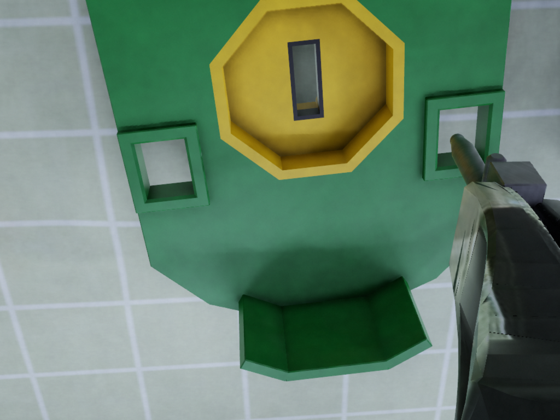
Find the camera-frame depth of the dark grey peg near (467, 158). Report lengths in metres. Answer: In camera coordinates, the dark grey peg near (467, 158) has a depth of 0.142 m.
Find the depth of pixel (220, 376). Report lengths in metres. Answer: In camera coordinates, pixel (220, 376) has a depth of 0.288 m.
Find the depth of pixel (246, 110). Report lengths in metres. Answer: In camera coordinates, pixel (246, 110) has a depth of 0.182 m.
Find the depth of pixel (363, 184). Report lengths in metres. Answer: In camera coordinates, pixel (363, 184) has a depth of 0.187 m.
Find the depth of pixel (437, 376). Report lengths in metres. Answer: In camera coordinates, pixel (437, 376) has a depth of 0.298 m.
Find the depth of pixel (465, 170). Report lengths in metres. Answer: In camera coordinates, pixel (465, 170) has a depth of 0.140 m.
